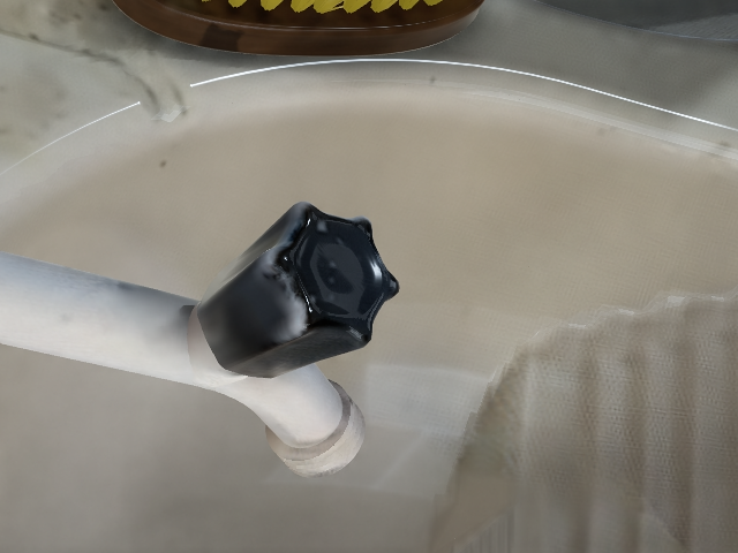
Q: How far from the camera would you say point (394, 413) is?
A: About 82.0 centimeters.
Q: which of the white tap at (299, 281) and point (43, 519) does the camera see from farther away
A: Point (43, 519).
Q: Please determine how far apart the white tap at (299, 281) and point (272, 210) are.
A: About 31.9 centimeters.
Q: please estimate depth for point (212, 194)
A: About 74.3 centimeters.
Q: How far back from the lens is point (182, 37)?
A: About 71.0 centimeters.
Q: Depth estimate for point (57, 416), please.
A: About 75.4 centimeters.
